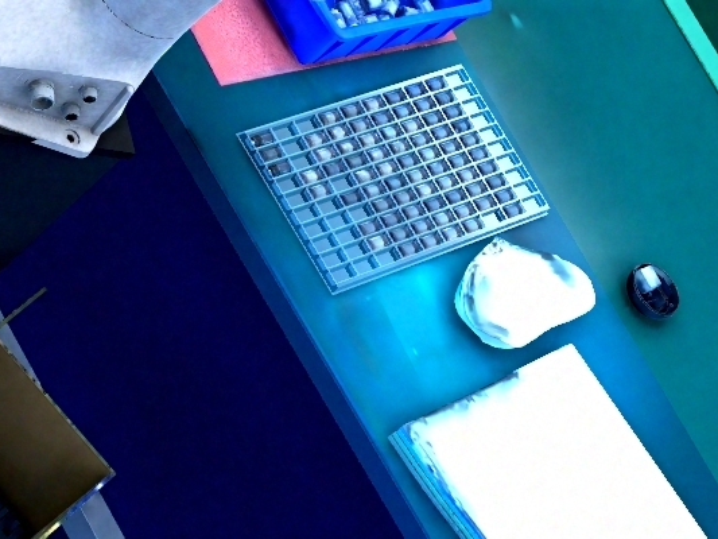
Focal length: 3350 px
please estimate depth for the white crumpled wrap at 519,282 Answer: about 3.21 m
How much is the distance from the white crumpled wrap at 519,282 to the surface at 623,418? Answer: about 0.17 m
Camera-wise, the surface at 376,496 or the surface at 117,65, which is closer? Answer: the surface at 117,65
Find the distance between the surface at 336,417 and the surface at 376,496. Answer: about 1.06 m
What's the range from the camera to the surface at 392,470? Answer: about 3.04 m
